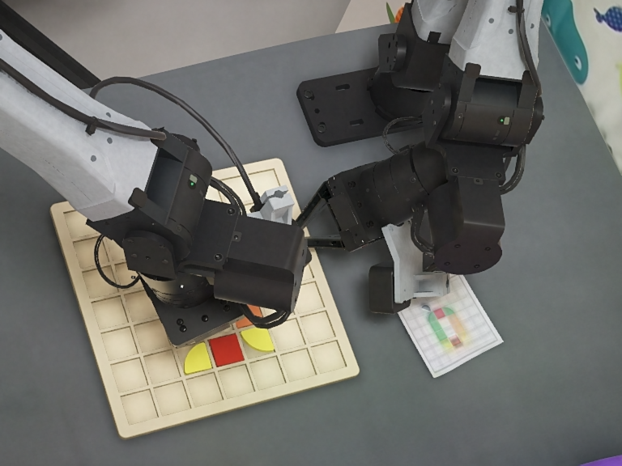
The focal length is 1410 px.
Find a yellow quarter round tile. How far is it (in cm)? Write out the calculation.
Location: (194, 362)
Edge pixels: (192, 348), (198, 372)
Apparent size = √((198 − 192)² + (372 − 348)²) = 25 px
True size ≈ 2.2 cm
Distance = focal length × true size ÷ apparent size = 1410 × 2.2 ÷ 25 = 124.1 cm
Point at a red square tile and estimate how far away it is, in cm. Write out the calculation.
Location: (233, 353)
Edge pixels: (212, 353), (240, 346)
Apparent size = √((240 − 212)² + (353 − 346)²) = 29 px
True size ≈ 2.6 cm
Distance = focal length × true size ÷ apparent size = 1410 × 2.6 ÷ 29 = 126.4 cm
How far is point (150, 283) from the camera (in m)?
1.041
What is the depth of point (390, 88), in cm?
134.3
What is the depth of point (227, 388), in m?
1.229
